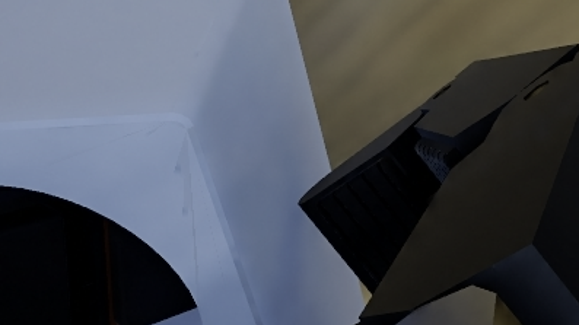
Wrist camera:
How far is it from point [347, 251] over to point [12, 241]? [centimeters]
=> 5.9 centimeters or so.
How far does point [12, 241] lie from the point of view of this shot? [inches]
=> Its depth is about 6.2 inches.
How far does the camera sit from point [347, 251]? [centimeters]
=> 18.2 centimeters or so.
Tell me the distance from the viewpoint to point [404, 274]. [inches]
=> It's about 3.6 inches away.
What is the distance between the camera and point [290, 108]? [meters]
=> 0.187 meters.
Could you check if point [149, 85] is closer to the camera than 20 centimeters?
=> Yep
